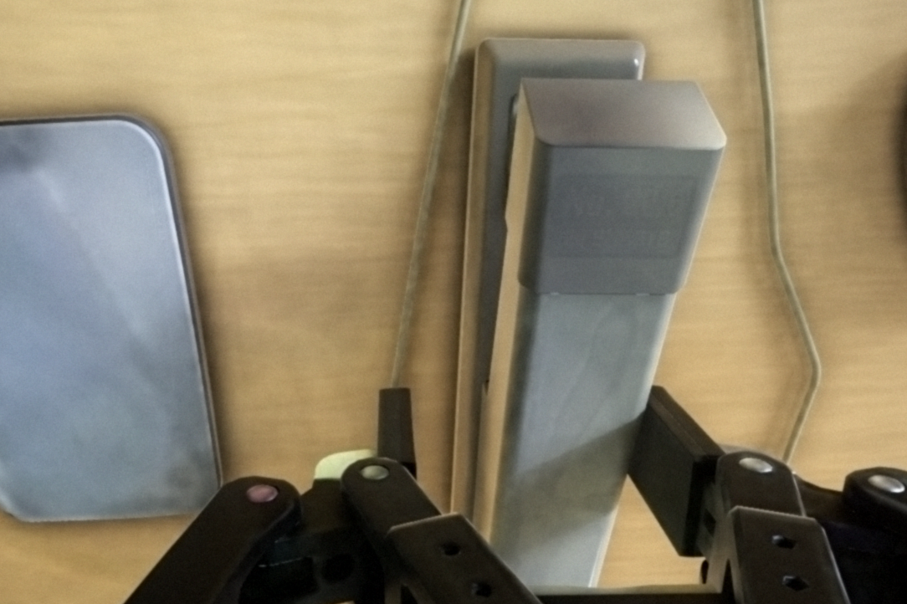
Straight-line range from the fingertips to the grey rectangular case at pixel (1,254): 5.2 inches.
In the end effector's own frame, reaching the spot at pixel (460,422) takes a move of 0.4 inches left, 0.5 inches down and 0.9 inches forward.
Lining up the fingers on the spot at pixel (883,363) means moving them 4.3 inches right and 0.1 inches up.
Ignoring sideways offset, the spot at pixel (883,363) is ahead of the fingertips along the approach axis by 1.3 inches.
